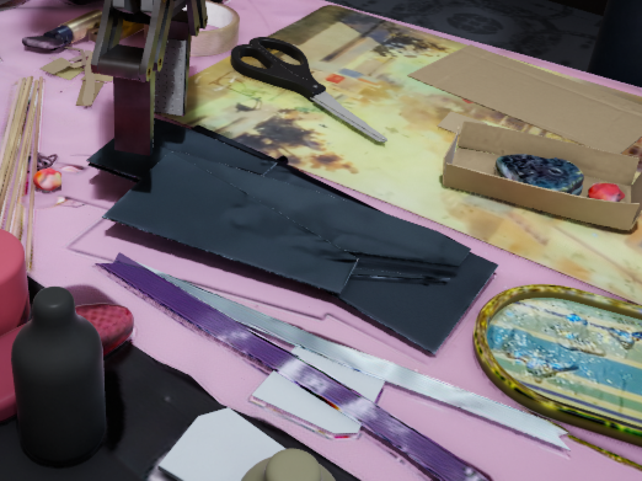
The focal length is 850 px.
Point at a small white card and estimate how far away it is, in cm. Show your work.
Position in the image: (322, 415)
Endpoints: (262, 382), (357, 430)
Size in pixels = sqrt((357 - 262)^2 + (430 - 382)^2) = 106 px
Real size: about 5.7 cm
Depth = focal length * real size / size in pixels = 850 * 5.7 / 106 = 45.7 cm
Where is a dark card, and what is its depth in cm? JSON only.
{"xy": [357, 220], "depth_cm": 57.1}
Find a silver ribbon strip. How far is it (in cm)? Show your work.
Position in the image: (392, 377)
Endpoints: (188, 293), (559, 436)
Size in pixels = sqrt((559 - 188)^2 + (436 - 293)^2) = 398 px
Real size: about 22.2 cm
Depth = focal length * real size / size in pixels = 850 * 22.2 / 398 = 47.4 cm
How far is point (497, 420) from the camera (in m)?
0.45
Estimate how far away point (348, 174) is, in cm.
65.1
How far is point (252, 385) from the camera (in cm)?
46.1
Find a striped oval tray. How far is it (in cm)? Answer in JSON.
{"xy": [632, 351], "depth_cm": 50.3}
